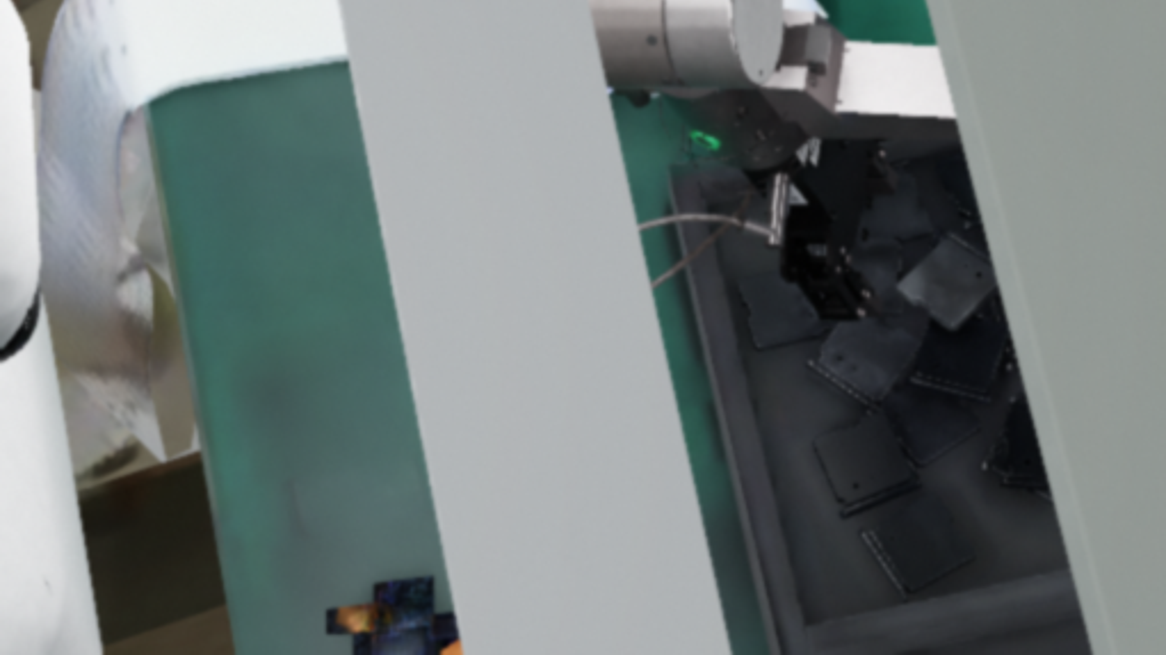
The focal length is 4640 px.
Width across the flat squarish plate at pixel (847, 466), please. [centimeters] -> That'd be about 4 cm.
